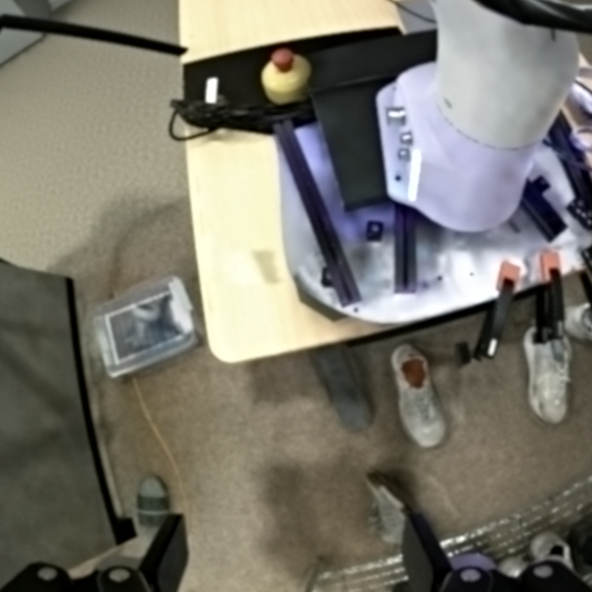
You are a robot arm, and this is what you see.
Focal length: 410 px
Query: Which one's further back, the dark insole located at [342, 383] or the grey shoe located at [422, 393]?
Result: the dark insole
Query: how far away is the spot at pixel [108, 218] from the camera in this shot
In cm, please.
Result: 146.2 centimetres
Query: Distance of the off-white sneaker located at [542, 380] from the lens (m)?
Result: 0.977 metres
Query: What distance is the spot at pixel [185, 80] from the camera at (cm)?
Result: 59.8 centimetres
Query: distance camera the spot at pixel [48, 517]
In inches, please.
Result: 32.3 inches
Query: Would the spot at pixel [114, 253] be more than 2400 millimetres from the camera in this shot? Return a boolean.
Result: false
